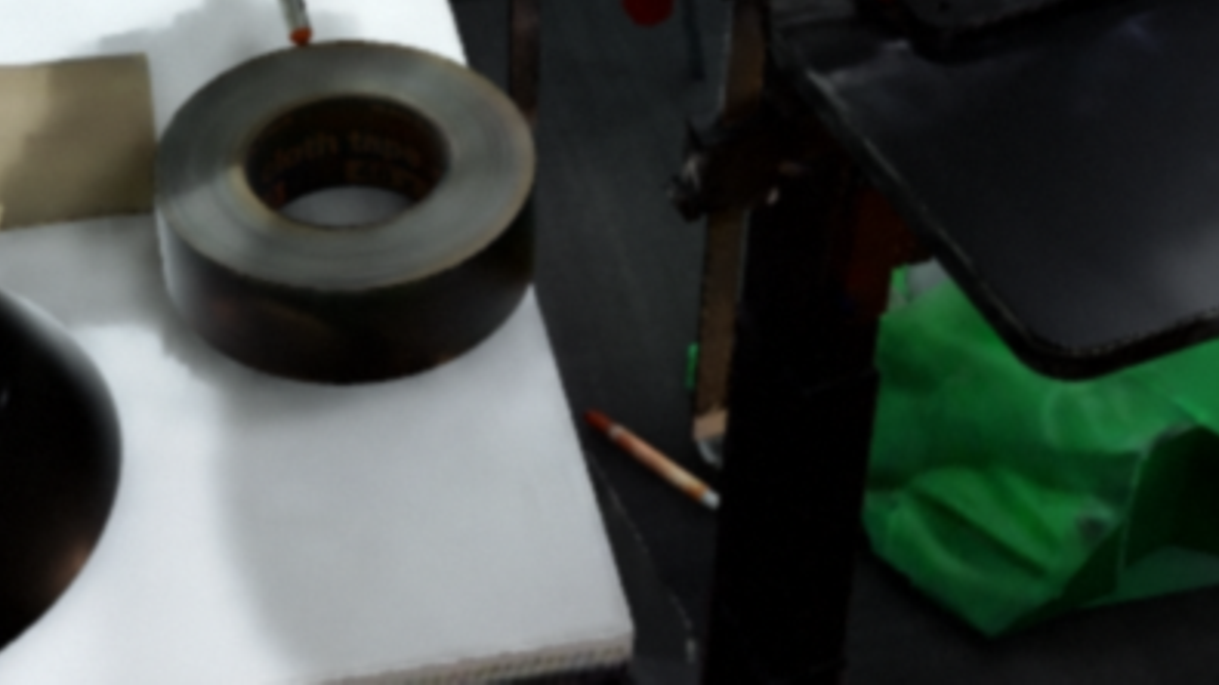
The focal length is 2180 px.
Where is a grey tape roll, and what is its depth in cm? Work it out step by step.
Pixel: (408, 269)
Endpoints: (157, 212), (536, 212)
Size in pixels = 536 - 157 = 379 px
Physical size ≈ 14.2 cm
Distance from the camera = focal length * physical size / size in pixels = 2180 * 14.2 / 379 = 81.7 cm
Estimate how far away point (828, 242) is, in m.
1.031
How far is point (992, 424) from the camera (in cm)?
156.4
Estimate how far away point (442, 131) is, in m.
0.847
